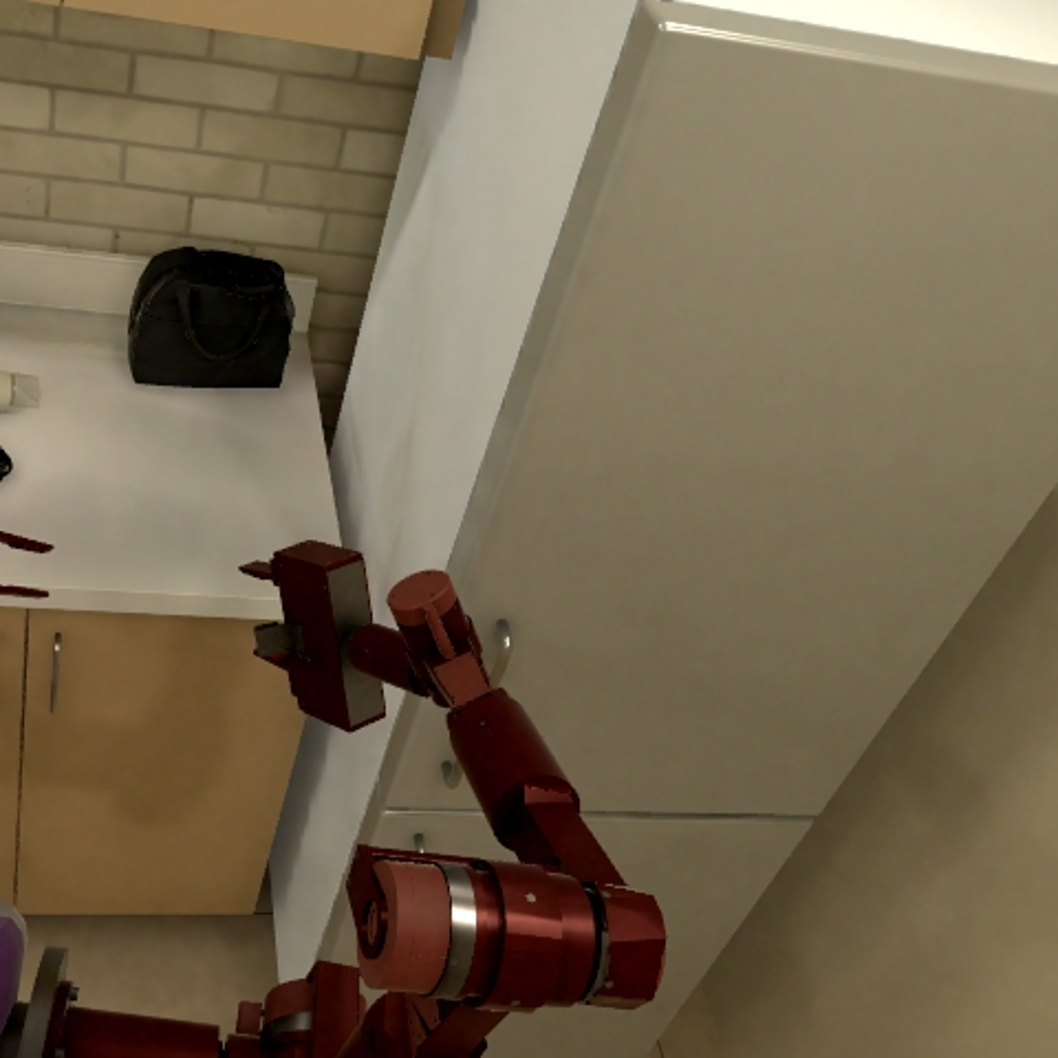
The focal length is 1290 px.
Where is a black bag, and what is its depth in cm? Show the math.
Position in the image: (239, 342)
Endpoints: (127, 317), (292, 317)
Apparent span = 292 - 127 = 165 px
True span ≈ 25.2 cm
Distance from the camera = focal length · true span / apparent span = 1290 · 25.2 / 165 = 197.0 cm
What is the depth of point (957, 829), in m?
1.767
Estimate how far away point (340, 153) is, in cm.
195.5
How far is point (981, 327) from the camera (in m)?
1.229
